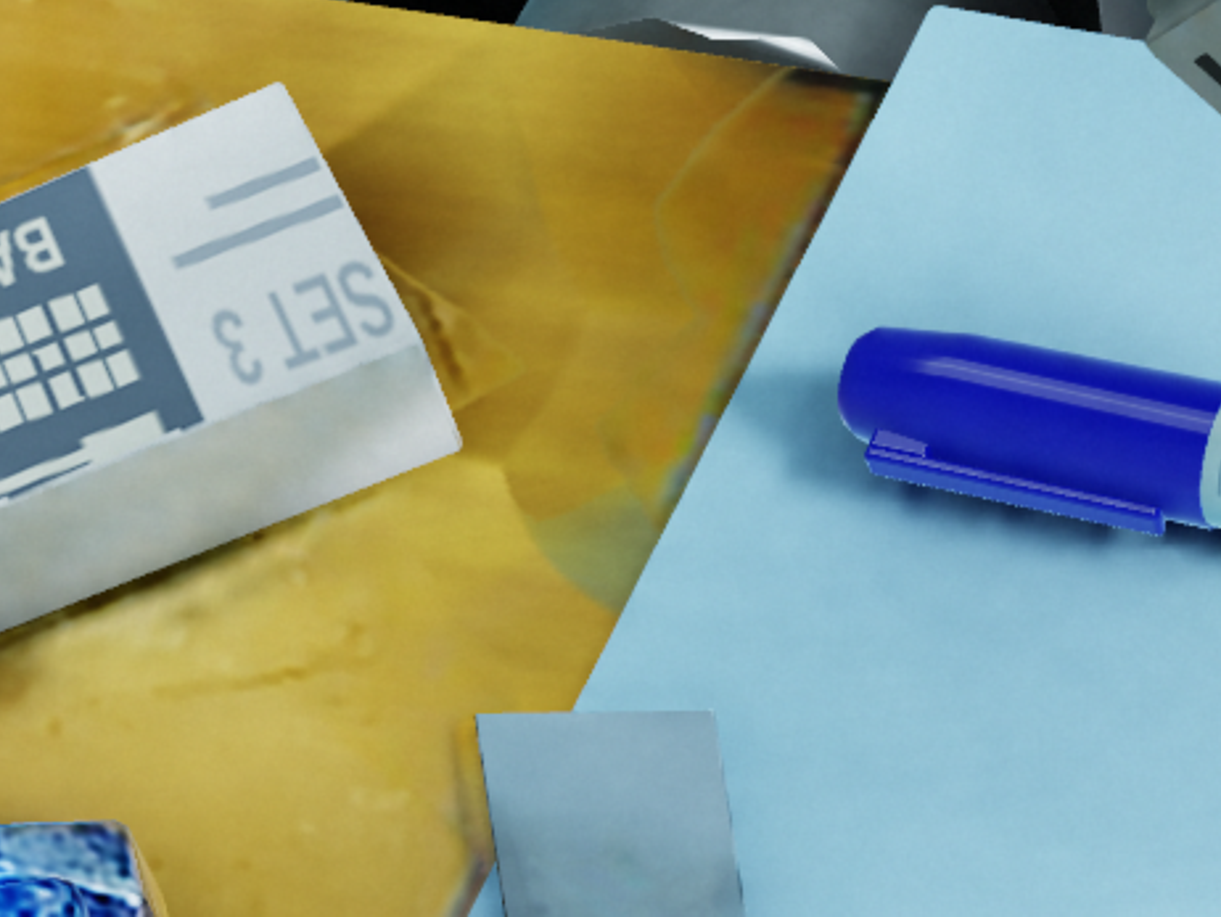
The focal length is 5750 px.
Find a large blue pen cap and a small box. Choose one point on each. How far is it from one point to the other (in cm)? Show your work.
Large blue pen cap: pixel (955, 440), depth ~ 61.7 cm
Small box: pixel (35, 339), depth ~ 64.9 cm
Difference across the image ~ 10.2 cm
Depth difference = 64.9 - 61.7 = 3.2 cm
Total distance = sqrt(difference across the image**2 + depth difference**2) = sqrt(10.2**2 + 3.2**2) = 10.7 cm
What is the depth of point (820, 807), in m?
0.61
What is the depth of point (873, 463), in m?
0.62
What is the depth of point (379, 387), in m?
0.64
